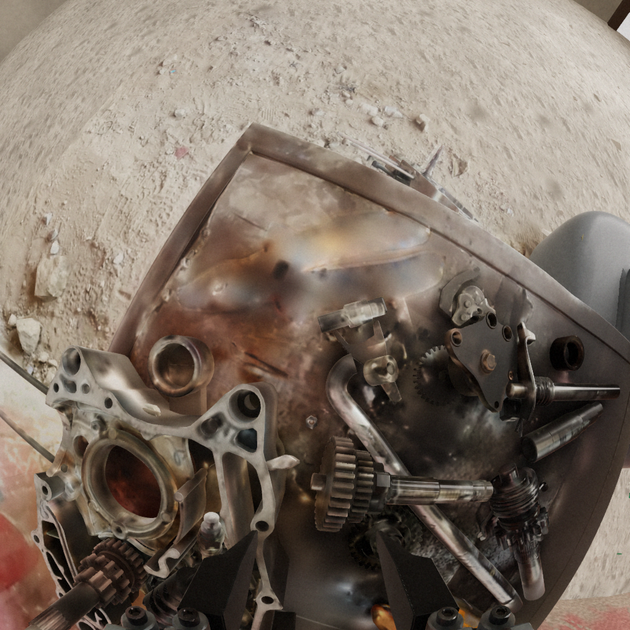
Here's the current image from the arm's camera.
Q: How far left or right should I steer the arm to line up with the stepped metal cylinder at (576, 422) in cm? Round it. Use signs: + is left.
A: -22
Q: side-to-side offset of the dark oil pump plate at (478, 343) from fingertips
(in cm) Round it. Count left as positive.
A: -11
Q: What is the depth value of the steel gear shaft at (341, 489) in cm? Round it.
A: 16
Q: How should I move — left/right, up/down — so the gripper aims at the dark sleeve in cm? Round it. Use signs: + is left and down.
A: (-23, -7)
Q: Quick one: depth of the silver crankcase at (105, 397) in cm? Round it.
A: 16
